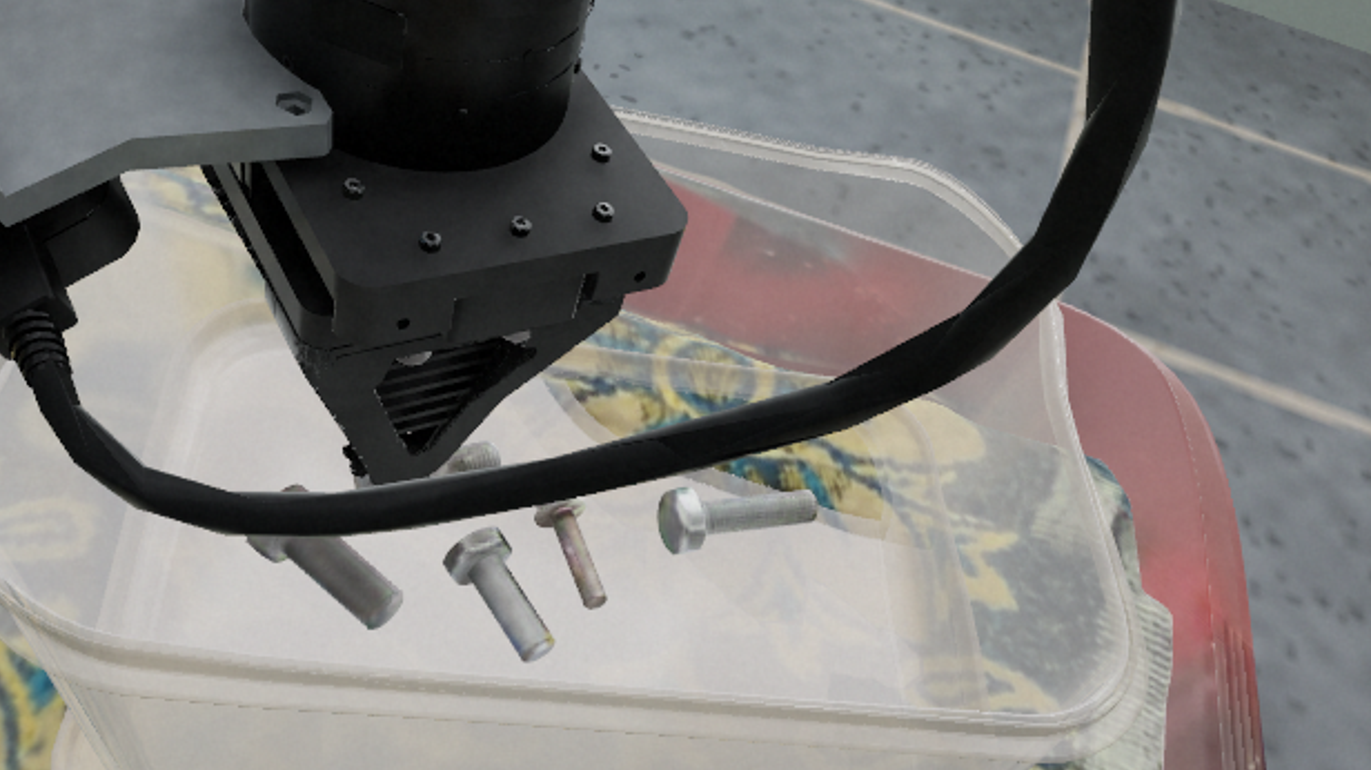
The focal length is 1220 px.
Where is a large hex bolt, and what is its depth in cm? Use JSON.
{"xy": [326, 561], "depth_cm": 29.1}
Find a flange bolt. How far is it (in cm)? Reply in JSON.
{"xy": [564, 515], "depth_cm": 31.8}
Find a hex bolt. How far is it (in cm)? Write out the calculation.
Location: (535, 639)
Opposite edges: (464, 536), (543, 656)
Span in pixels = √((543 - 464)² + (656 - 536)²) = 144 px
True span ≈ 3.5 cm
Distance = focal length × true span / span in pixels = 1220 × 3.5 / 144 = 29.7 cm
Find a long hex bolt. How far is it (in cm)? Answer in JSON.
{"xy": [760, 512], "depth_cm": 33.0}
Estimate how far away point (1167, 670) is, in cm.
33.4
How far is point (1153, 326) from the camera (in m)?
1.760
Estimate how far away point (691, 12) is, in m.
2.064
